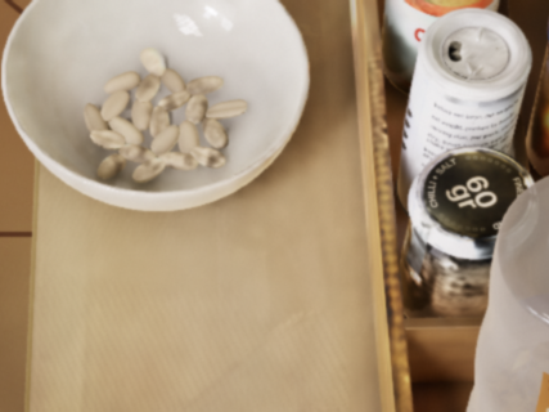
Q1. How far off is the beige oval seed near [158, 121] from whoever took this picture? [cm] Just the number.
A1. 118.4

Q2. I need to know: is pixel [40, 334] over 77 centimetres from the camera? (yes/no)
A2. yes

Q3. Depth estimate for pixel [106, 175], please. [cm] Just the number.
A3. 116.2

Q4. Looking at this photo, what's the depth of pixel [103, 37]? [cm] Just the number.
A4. 120.4

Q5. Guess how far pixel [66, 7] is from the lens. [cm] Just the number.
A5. 119.0

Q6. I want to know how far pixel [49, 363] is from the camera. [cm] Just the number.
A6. 112.0

